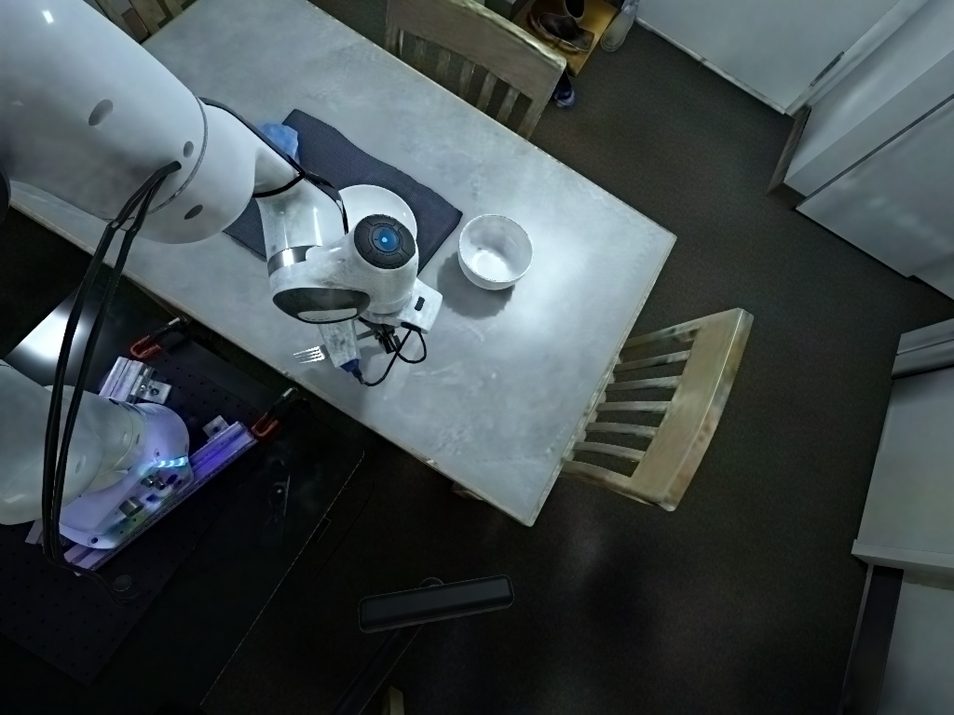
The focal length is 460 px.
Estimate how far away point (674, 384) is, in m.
0.973
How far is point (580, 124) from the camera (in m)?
2.127
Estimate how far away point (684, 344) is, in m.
1.905
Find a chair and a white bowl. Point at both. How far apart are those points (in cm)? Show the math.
Chair: pixel (530, 70), depth ≈ 104.7 cm
White bowl: pixel (489, 258), depth ≈ 98.5 cm
Gap across the image ≈ 45.1 cm
Depth gap = 104.7 - 98.5 = 6.2 cm
Straight-line distance = sqrt(gap across the image^2 + depth gap^2) = sqrt(45.1^2 + 6.2^2) = 45.5 cm
